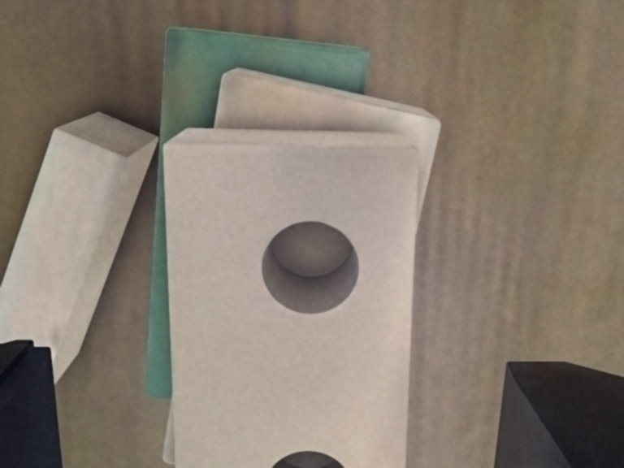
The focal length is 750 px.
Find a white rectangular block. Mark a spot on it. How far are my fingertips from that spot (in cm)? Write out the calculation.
Where the fingertips would meet: at (279, 437), depth ≈ 8.8 cm
White rectangular block: at (339, 361), depth ≈ 9.1 cm
Forward = object depth − fingertip depth = 9.1 − 8.8 = 0.3 cm
Right of the fingertips ≈ 0.7 cm
Down from the fingertips ≈ -0.8 cm
Distance = √(forward² + right² + down²) = √(0.3² + 0.7² + (-0.8)²) = 1.1 cm
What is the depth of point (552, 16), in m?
0.165
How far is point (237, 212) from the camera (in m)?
0.087
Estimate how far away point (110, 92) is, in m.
0.169
